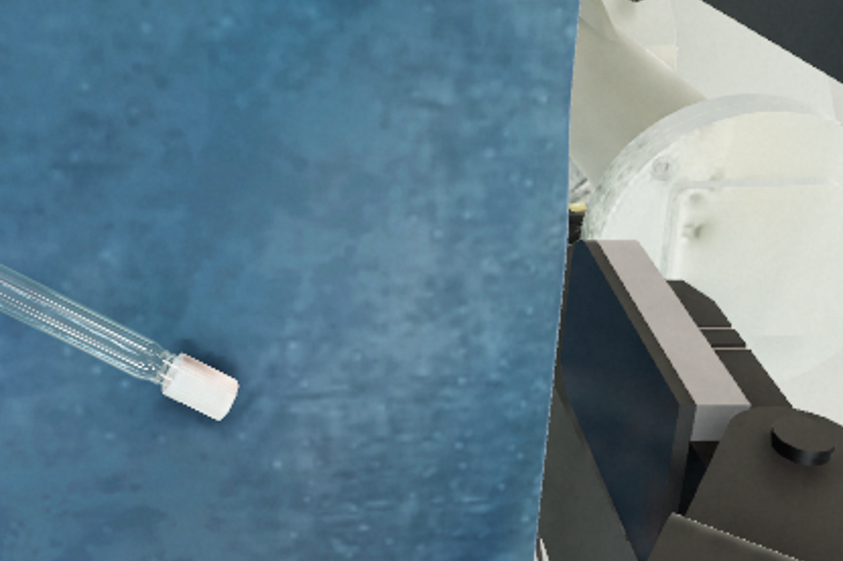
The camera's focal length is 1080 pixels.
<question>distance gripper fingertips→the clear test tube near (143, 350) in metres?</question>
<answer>Close to 0.323 m.</answer>
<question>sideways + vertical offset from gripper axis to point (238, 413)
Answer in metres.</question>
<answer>Move 0.018 m left and 0.220 m down.</answer>
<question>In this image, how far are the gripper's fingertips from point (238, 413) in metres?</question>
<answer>The gap is 0.355 m.</answer>
